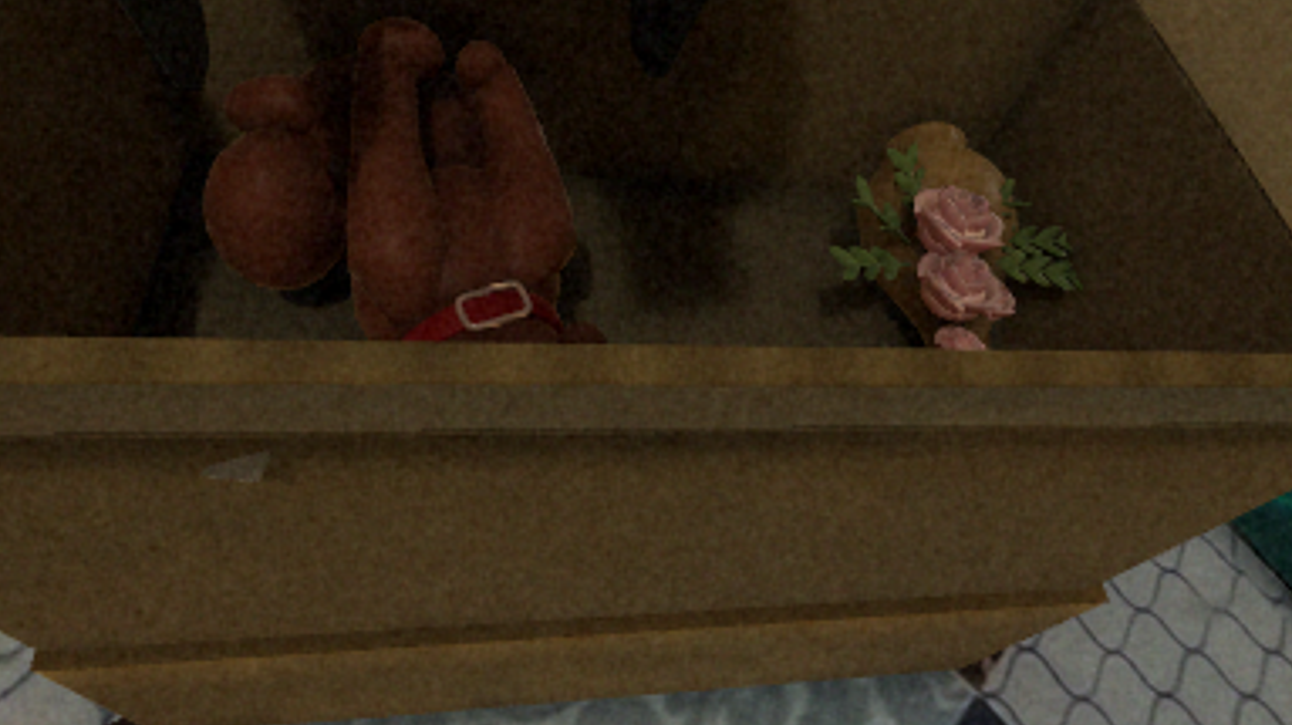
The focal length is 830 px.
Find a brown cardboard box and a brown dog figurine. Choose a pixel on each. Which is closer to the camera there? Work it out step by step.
Brown cardboard box: pixel (527, 665), depth ≈ 22.0 cm
Brown dog figurine: pixel (369, 190), depth ≈ 18.4 cm
Comparison: 18.4 < 22.0
Closer to the camera: brown dog figurine
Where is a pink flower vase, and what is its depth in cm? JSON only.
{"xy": [936, 227], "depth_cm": 22.7}
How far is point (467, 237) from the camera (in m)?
0.192
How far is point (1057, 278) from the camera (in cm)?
24.2
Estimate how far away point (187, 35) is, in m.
0.121
